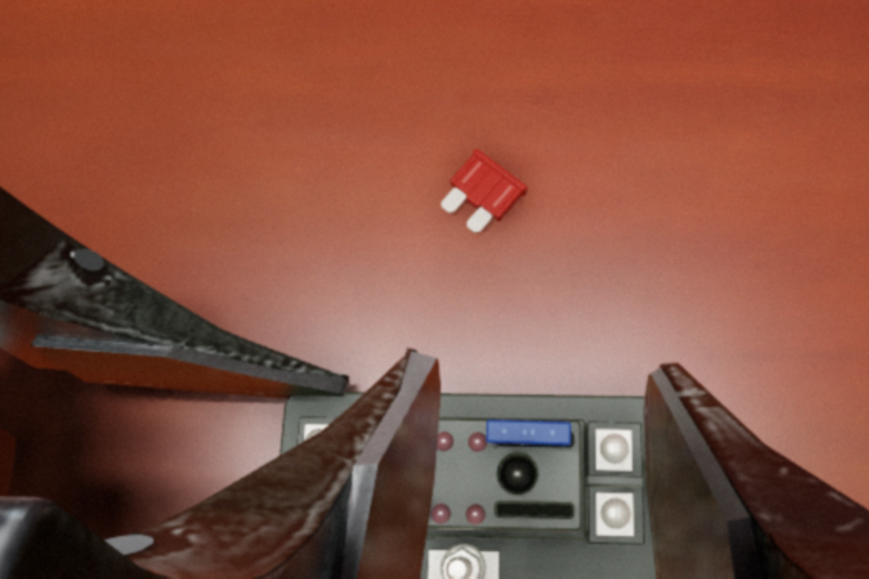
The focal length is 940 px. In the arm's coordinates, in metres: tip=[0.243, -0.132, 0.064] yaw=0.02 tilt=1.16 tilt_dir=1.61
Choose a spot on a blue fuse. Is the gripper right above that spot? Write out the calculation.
Blue fuse: at (547, 436)
Going straight down, the gripper lands at: (543, 422)
Offset right in the picture ≈ 0.001 m
Offset up in the picture ≈ -0.004 m
Picture right, in the arm's axes = (cos(yaw), sin(yaw)) = (cos(0.02), sin(0.02)) = (1.000, 0.020)
Picture up, in the arm's axes = (-sin(yaw), cos(yaw)) = (-0.020, 1.000)
Move = offset right · picture right + offset up · picture up = 0.001 · (1.000, 0.020) + (-0.004) · (-0.020, 1.000) = (0.001, -0.004) m
New position = tip + move = (0.243, -0.132) + (0.001, -0.004) = (0.244, -0.136) m
Distance to move = √(0.001² + (-0.004)²) = 0.004 m
Lined up (within 0.02 m)? 0.004 < 0.02, so yes
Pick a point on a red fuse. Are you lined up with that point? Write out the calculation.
Red fuse: at (487, 177)
Going straight down, the gripper lands at: (543, 422)
Offset right in the picture ≈ -0.019 m
Offset up in the picture ≈ 0.071 m
Picture right, in the arm's axes = (cos(yaw), sin(yaw)) = (cos(0.02), sin(0.02)) = (1.000, 0.020)
Picture up, in the arm's axes = (-sin(yaw), cos(yaw)) = (-0.020, 1.000)
Move = offset right · picture right + offset up · picture up = -0.019 · (1.000, 0.020) + 0.071 · (-0.020, 1.000) = (-0.020, 0.071) m
New position = tip + move = (0.243, -0.132) + (-0.020, 0.071) = (0.223, -0.061) m
Distance to move = √((-0.020)² + 0.071²) = 0.074 m
Lined up (within 0.02 m)? 0.074 ≥ 0.02, so no
